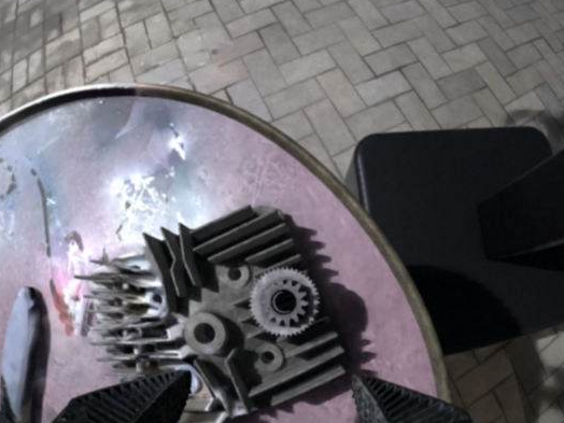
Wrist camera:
What's the distance to the grey metal gear at 299,322 from the camera position (centimetres)?
20.6 centimeters
What's the distance to the brush at 19,364 from the camera position (centimetres)?
23.0 centimeters
What's the distance to the point at 536,366 from the camera position (centimetres)?
99.5 centimeters
What's the distance to the point at 363,409 from the camera position (centimetres)?
12.2 centimeters
What's the distance to the point at 404,30 from the camera position (centimetres)?
137.2 centimeters
What's the distance to the point at 300,389 from the camera position (centimetres)?
21.0 centimeters
